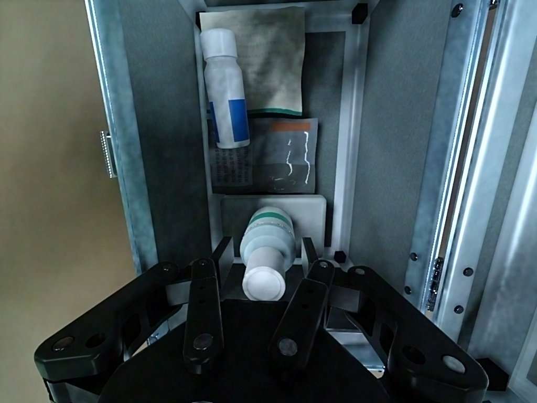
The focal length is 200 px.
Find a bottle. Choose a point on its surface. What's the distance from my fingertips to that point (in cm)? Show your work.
Where the fingertips would meet: at (267, 246), depth ≈ 16.4 cm
Bottle: at (223, 54), depth ≈ 14.3 cm
Forward = object depth − fingertip depth = 14.3 − 16.4 = -2.1 cm
Right of the fingertips ≈ -3.1 cm
Down from the fingertips ≈ -14.0 cm
Straight-line distance = √(forward² + right² + down²) = √((-2.1)² + (-3.1)² + (-14.0)²) = 14.5 cm
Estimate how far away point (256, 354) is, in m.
0.065
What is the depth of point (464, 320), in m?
0.104
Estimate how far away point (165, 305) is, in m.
0.111
